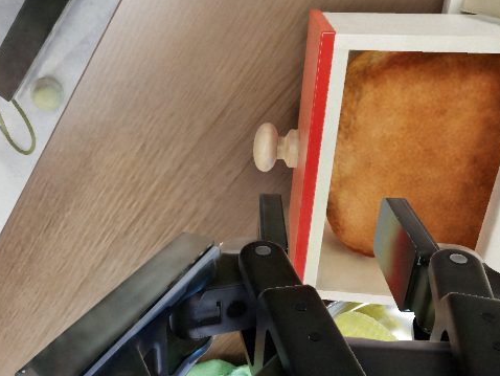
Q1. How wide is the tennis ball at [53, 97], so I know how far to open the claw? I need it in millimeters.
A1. 62 millimeters

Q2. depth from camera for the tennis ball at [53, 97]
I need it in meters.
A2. 0.934 meters

